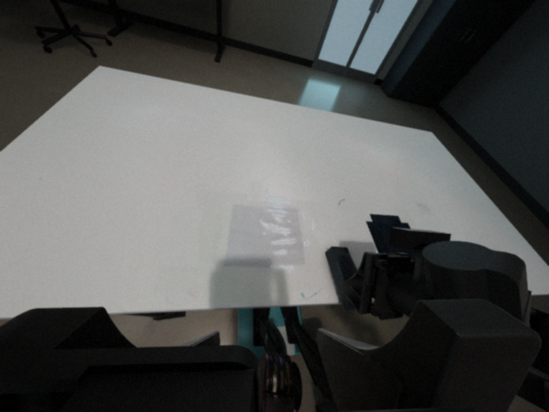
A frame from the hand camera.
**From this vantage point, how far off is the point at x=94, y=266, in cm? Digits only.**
32.3

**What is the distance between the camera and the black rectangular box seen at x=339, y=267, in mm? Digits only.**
385

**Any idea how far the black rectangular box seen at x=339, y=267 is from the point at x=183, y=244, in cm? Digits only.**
32.7

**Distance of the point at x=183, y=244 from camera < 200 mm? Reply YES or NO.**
NO

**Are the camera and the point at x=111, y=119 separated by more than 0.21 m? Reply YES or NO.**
YES

